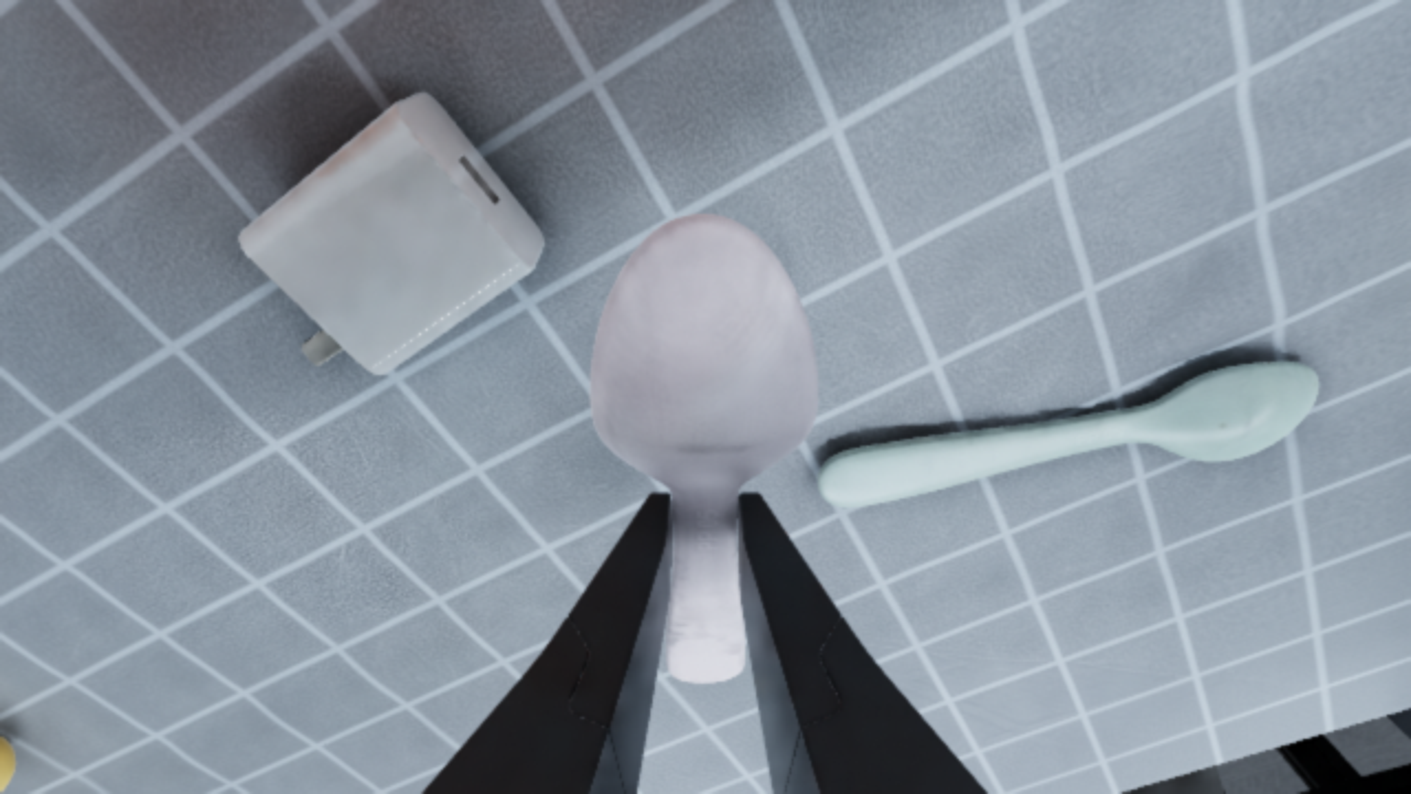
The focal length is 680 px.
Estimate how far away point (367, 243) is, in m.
0.154
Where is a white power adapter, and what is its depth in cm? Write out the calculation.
Location: (367, 230)
Opposite edges: (306, 312), (489, 166)
Size in the image = √((489 − 306)² + (312 − 166)²) = 234 px
Actual size ≈ 5.6 cm
Distance = focal length × actual size / size in the image = 680 × 5.6 / 234 = 16.3 cm
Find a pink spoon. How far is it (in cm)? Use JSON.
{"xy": [735, 367], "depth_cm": 8.8}
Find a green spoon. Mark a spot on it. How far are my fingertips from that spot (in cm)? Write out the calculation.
Where the fingertips would meet: pixel (711, 502), depth ≈ 13.2 cm
Green spoon: pixel (922, 466), depth ≈ 21.8 cm
Forward = object depth − fingertip depth = 21.8 − 13.2 = 8.6 cm
Right of the fingertips ≈ 6.8 cm
Down from the fingertips ≈ 0.2 cm
Straight-line distance = √(forward² + right² + down²) = √(8.6² + 6.8² + 0.2²) = 11.0 cm
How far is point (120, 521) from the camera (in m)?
0.223
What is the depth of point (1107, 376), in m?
0.213
